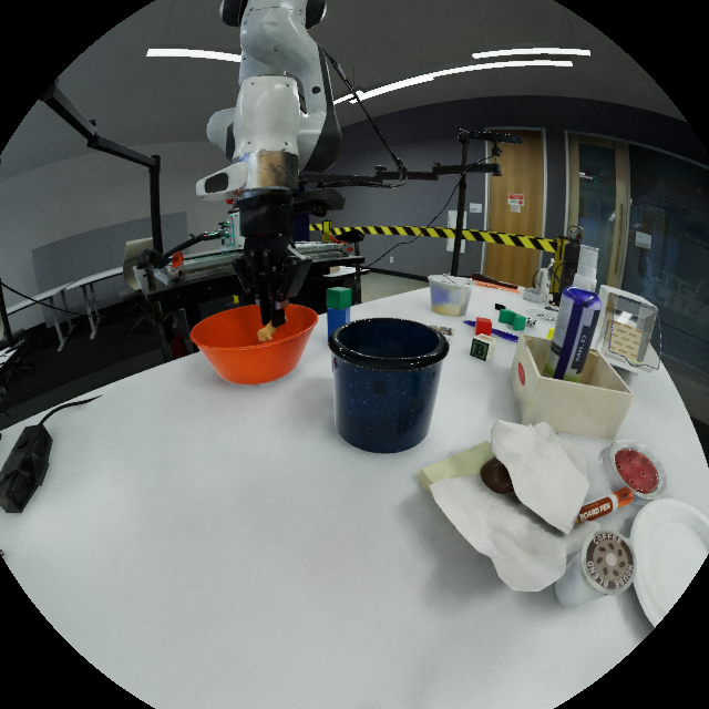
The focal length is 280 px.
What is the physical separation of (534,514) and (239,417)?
28.7 centimetres

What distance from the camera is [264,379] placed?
33.0cm

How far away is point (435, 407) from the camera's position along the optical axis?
11.84 inches

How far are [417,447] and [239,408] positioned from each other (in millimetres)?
195

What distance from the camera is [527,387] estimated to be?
0.865 ft

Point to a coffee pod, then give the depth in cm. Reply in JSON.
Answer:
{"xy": [593, 557], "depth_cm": 8.7}

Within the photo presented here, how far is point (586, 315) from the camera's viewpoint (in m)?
0.23

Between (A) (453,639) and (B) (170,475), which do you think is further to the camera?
(B) (170,475)

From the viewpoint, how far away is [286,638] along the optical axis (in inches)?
3.72

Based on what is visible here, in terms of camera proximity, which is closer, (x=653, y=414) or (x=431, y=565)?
(x=431, y=565)

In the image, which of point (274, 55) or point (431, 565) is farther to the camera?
point (274, 55)

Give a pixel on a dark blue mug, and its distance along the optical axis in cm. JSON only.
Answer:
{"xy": [383, 418], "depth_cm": 21.7}

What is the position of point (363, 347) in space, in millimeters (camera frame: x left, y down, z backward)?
(-9, -7, -283)

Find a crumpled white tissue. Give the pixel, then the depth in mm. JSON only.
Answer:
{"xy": [546, 534], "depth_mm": 124}

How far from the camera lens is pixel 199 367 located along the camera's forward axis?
14.90 inches

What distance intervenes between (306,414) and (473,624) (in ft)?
0.80

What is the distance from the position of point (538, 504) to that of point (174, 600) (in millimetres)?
247

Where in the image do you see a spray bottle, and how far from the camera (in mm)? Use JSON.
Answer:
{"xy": [571, 335], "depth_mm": 246}

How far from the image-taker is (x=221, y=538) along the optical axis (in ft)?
0.50

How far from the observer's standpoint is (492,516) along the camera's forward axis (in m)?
0.15

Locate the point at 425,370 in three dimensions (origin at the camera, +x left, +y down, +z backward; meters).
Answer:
(-0.054, 0.012, -0.205)
